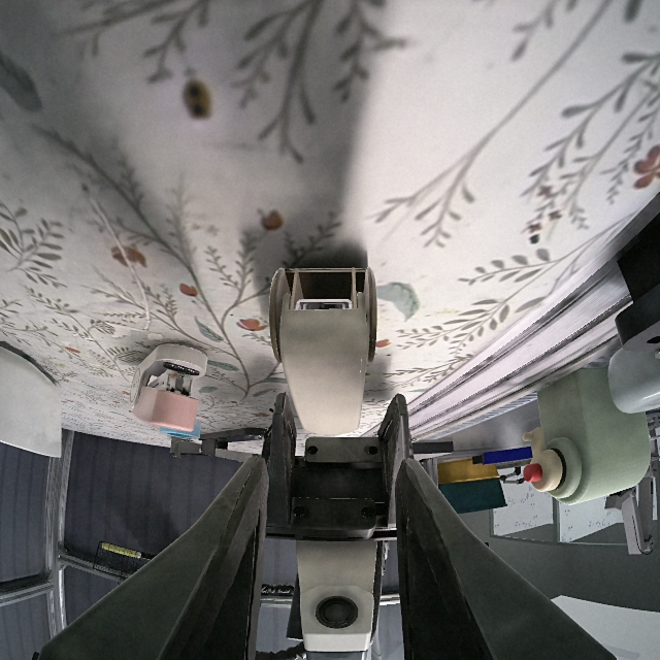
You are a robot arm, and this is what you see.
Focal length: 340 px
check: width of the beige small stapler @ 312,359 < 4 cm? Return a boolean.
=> true
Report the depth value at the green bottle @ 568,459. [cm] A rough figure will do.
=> It's roughly 17 cm from the lens.
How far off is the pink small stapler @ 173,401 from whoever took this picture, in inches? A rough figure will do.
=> It's about 5 in away.
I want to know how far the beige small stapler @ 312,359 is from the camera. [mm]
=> Looks like 83 mm.
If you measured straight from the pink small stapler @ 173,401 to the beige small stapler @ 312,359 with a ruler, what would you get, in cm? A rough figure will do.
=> 9 cm
